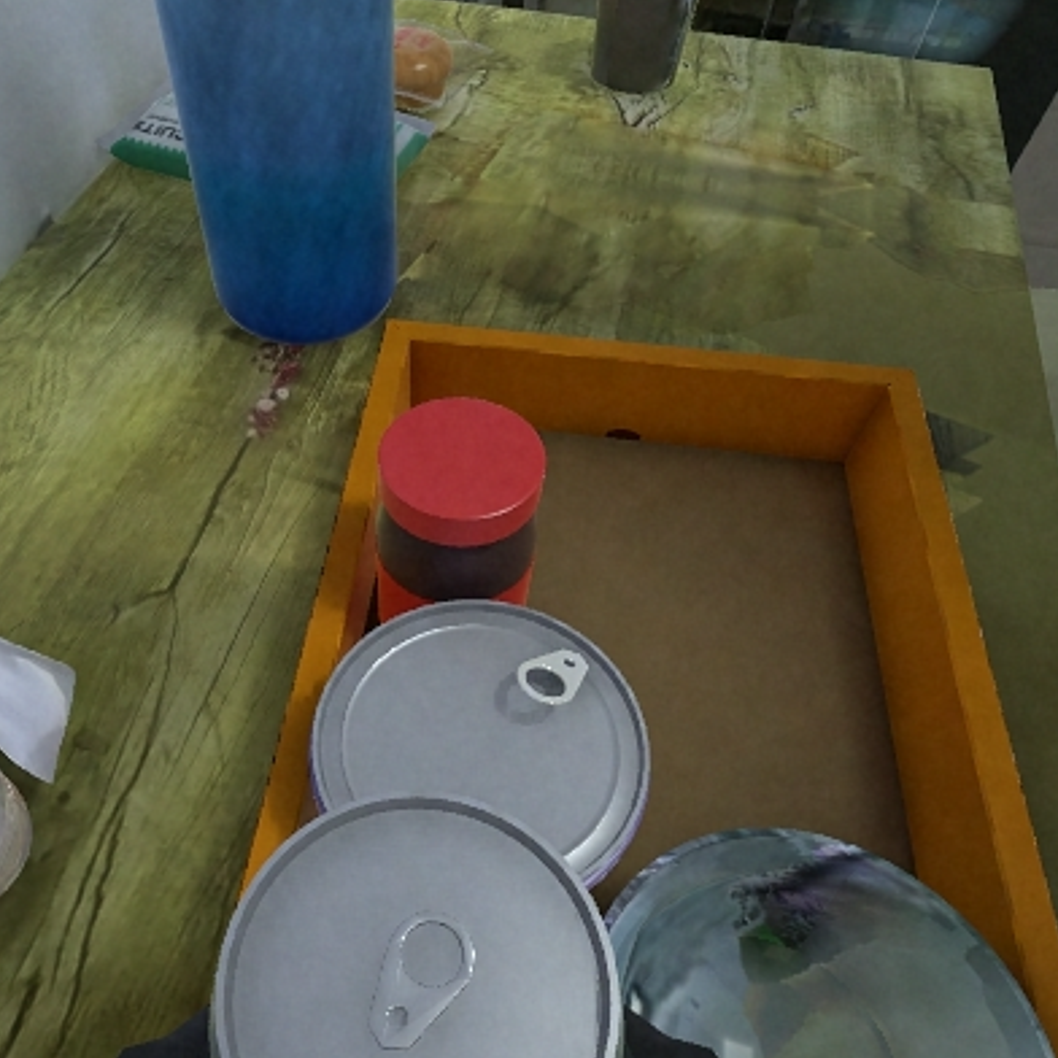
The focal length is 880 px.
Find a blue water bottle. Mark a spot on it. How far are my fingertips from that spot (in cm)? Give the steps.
Where the fingertips would meet: pixel (415, 984), depth ≈ 16.7 cm
Blue water bottle: pixel (287, 85), depth ≈ 37.1 cm
Forward = object depth - fingertip depth = 37.1 - 16.7 = 20.4 cm
Right of the fingertips ≈ -5.2 cm
Down from the fingertips ≈ -29.4 cm
Straight-line distance = √(forward² + right² + down²) = √(20.4² + (-5.2)² + (-29.4)²) = 36.2 cm
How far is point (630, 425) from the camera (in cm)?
43.5
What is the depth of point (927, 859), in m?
0.313
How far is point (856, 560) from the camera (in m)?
0.400
